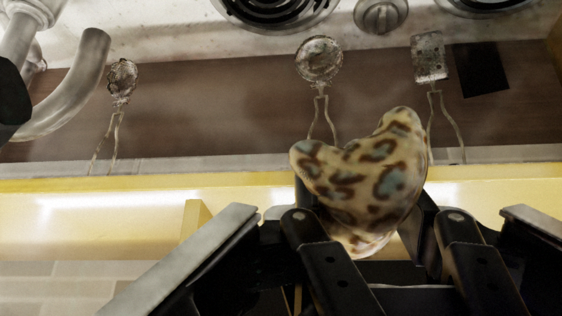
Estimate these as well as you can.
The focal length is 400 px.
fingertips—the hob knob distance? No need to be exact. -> 28cm
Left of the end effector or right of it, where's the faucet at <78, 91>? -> left
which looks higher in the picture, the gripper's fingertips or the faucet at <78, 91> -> the faucet at <78, 91>
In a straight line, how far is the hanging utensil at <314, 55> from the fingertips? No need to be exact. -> 23cm
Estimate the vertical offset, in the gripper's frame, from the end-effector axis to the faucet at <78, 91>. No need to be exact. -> 2cm up
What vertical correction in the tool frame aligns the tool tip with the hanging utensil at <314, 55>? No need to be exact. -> 3cm up
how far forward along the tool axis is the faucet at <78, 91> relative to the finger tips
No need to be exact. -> 10cm
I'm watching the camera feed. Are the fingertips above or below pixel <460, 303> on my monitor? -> above
